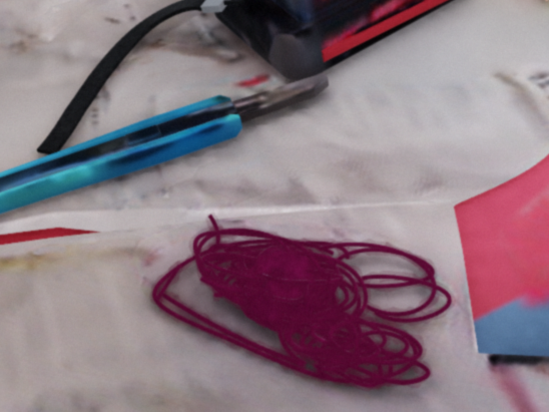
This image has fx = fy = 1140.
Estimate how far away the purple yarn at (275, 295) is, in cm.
46.9
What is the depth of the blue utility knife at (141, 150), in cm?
54.5
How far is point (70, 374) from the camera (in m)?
0.436
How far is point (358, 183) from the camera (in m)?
0.502
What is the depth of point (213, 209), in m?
0.495
